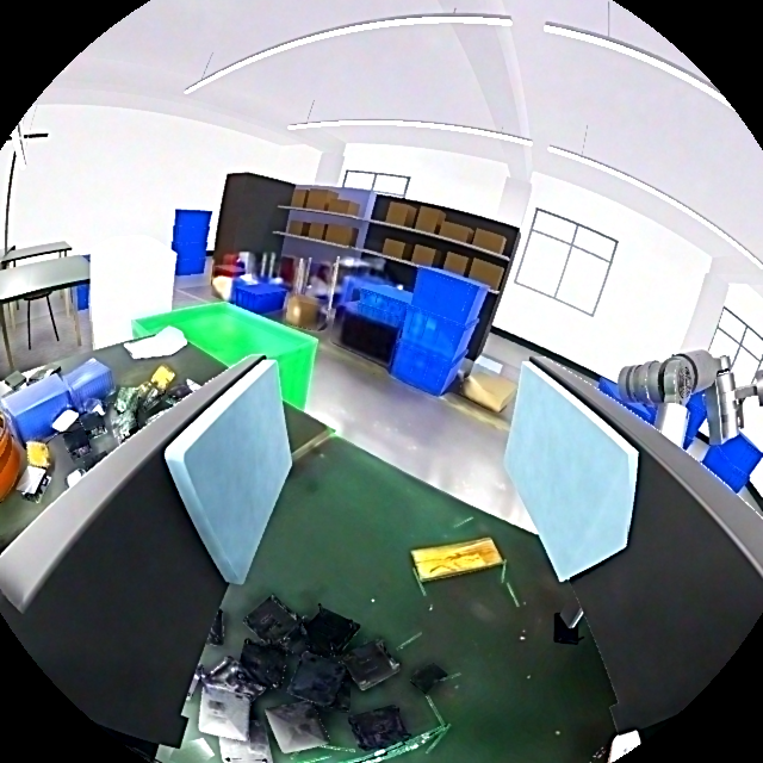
Work out where to send the fingers, relative to themselves, to reach the spot at pixel (403,570). [inches]
right 0.7 in, down 11.0 in and forward 5.7 in
Give me the in-plane correction for aiming the gripper at the spot at pixel (376,575). [inches]
left 0.5 in and down 10.7 in
Which way is the spot at pixel (674,385) from the fingertips, left or right, and how far in inches?
right 12.2 in
